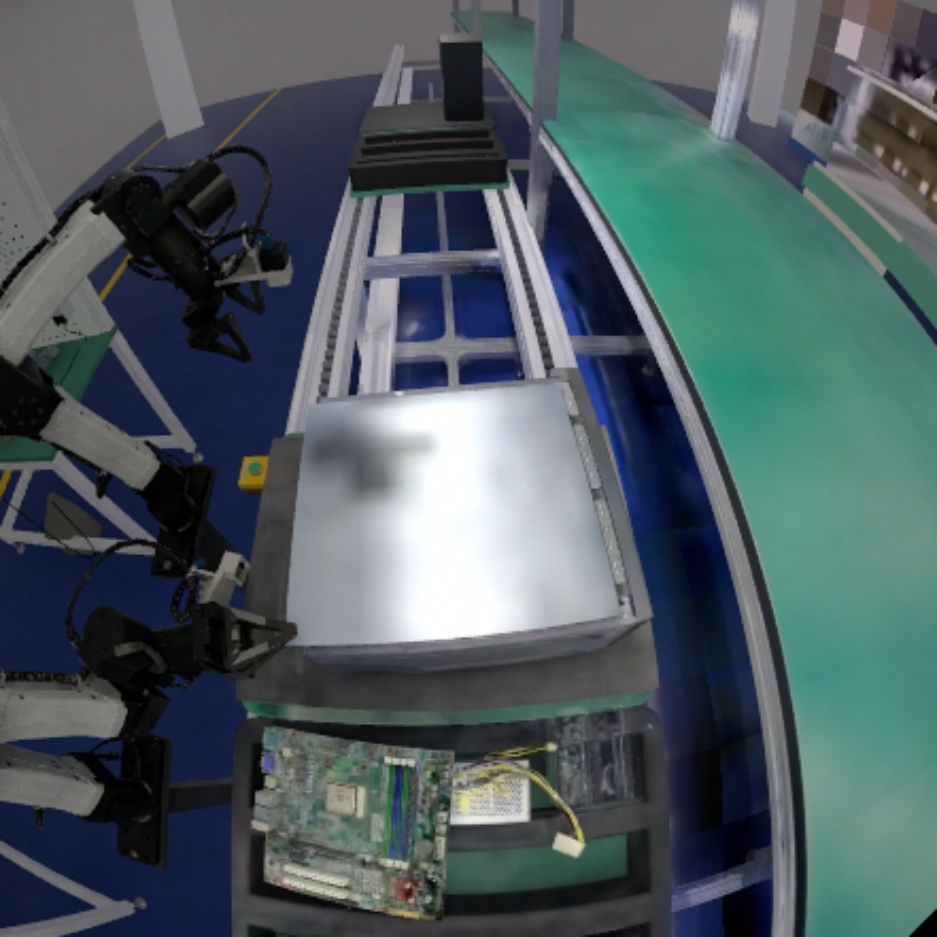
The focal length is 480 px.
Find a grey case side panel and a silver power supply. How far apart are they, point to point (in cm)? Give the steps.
Grey case side panel: pixel (445, 481), depth ~ 57.0 cm
Silver power supply: pixel (483, 799), depth ~ 45.7 cm
Gap across the image ~ 38.7 cm
Depth gap = 57.0 - 45.7 = 11.3 cm
Straight-line distance = sqrt(gap across the image**2 + depth gap**2) = sqrt(38.7**2 + 11.3**2) = 40.3 cm
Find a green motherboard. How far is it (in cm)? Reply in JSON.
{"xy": [381, 855], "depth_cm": 42.3}
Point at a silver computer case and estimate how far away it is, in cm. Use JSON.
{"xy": [379, 659], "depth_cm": 48.2}
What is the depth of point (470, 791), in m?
0.47
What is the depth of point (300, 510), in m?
0.56
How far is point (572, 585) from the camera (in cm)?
47.6
